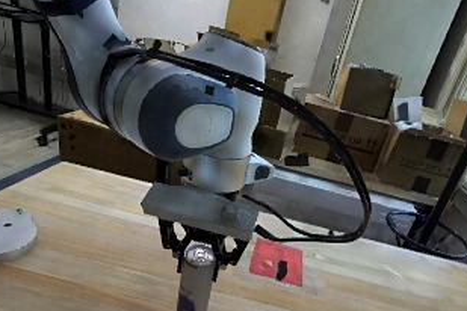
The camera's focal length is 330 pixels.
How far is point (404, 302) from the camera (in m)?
0.788
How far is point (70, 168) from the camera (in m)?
0.986
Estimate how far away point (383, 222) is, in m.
1.558
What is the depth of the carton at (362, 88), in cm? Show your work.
Actual size ≈ 28.5 cm
Opposite edges: (338, 83), (394, 96)
Apparent size = √((394 - 338)² + (96 - 83)²) = 57 px
Distance from the camera = focal length × actual size / apparent size = 330 × 28.5 / 57 = 165.0 cm
